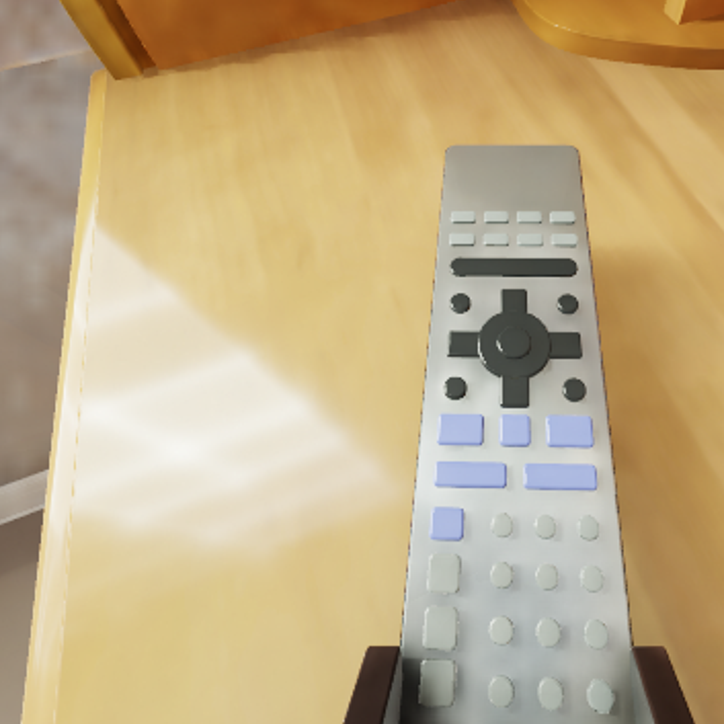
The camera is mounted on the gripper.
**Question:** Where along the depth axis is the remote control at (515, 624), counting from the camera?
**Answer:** Around 0.123 meters.

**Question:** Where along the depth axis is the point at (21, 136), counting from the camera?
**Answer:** Around 0.457 meters.

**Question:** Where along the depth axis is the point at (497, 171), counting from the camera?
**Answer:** Around 0.168 meters.

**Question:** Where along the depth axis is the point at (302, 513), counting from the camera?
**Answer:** Around 0.209 meters.

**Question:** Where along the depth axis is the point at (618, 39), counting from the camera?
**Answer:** Around 0.241 meters.

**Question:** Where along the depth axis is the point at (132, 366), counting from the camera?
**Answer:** Around 0.253 meters.

